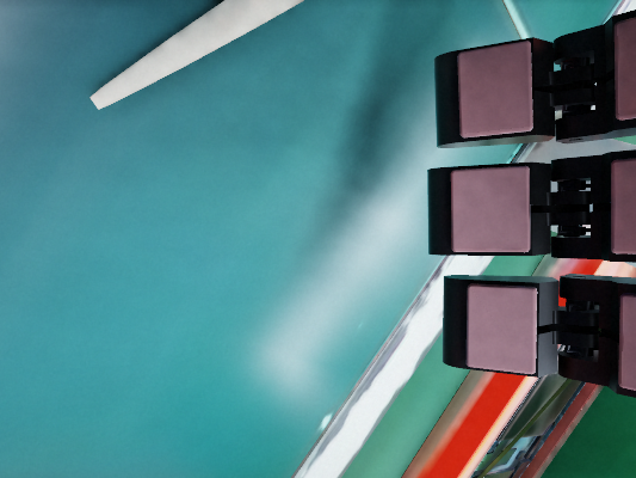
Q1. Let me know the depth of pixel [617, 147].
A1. 23.5 cm

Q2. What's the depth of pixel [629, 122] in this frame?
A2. 12.2 cm

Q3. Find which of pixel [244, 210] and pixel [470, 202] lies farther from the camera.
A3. pixel [244, 210]

